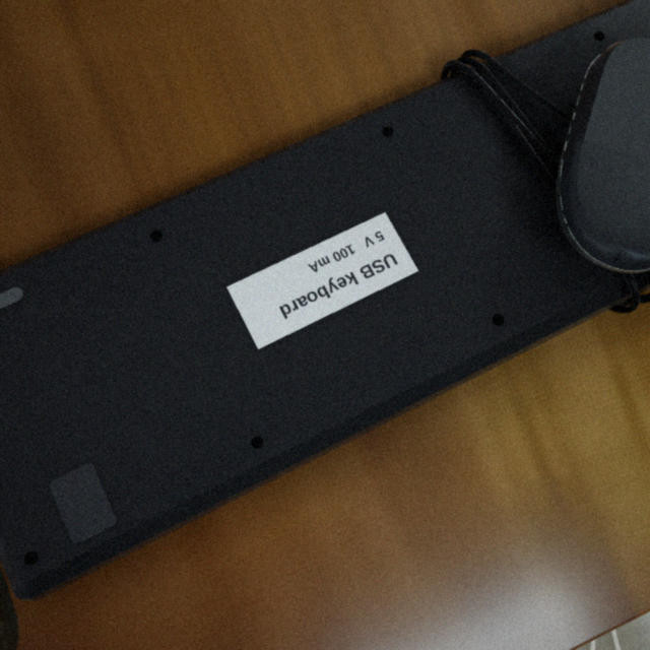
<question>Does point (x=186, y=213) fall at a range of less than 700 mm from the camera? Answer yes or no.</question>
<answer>yes</answer>
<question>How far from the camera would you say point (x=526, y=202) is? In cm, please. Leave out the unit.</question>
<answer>31.4</answer>
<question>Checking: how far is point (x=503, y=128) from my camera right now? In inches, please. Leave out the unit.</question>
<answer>12.7</answer>
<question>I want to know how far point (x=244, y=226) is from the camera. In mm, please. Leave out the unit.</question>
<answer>306</answer>
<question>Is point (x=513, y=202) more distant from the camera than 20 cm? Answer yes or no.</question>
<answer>yes</answer>
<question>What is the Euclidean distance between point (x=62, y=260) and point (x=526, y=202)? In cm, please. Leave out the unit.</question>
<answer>20.2</answer>
